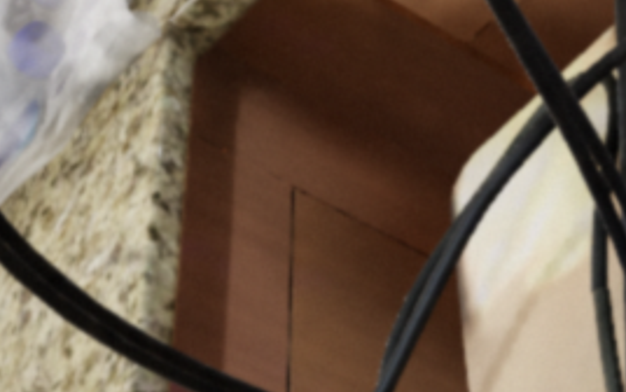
Measured point to point, the surface at x=606, y=199 and the surface at x=134, y=283 are 335 mm apart.
Along the camera's viewing axis, the surface at x=454, y=3 is 1028 mm out.
The distance between the camera and the surface at x=384, y=262 comes out to 1047 mm.
